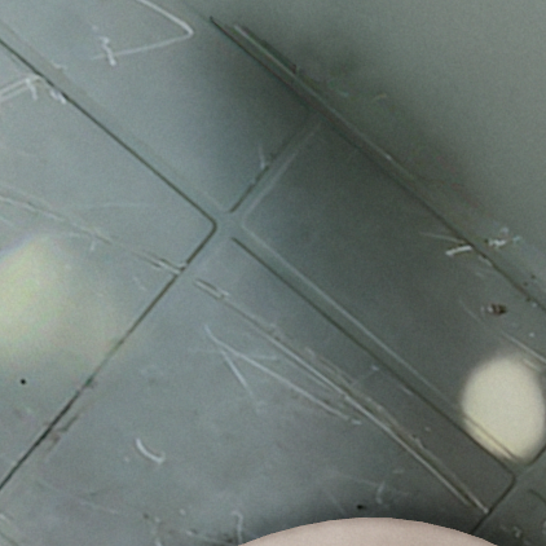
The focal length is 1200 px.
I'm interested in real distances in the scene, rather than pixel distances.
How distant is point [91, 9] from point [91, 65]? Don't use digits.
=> Fifteen millimetres.
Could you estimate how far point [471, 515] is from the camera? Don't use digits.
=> Three hundred thirty-one millimetres.
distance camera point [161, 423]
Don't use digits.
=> Three hundred thirty-five millimetres.
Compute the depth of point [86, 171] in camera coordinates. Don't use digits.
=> Three hundred thirty-six millimetres.
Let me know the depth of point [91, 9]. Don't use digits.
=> Three hundred thirty-six millimetres.
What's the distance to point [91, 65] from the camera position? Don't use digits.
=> Three hundred thirty-six millimetres.
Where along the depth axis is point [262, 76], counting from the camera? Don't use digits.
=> Three hundred thirty-four millimetres.
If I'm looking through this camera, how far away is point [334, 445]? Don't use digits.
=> Three hundred thirty-three millimetres.
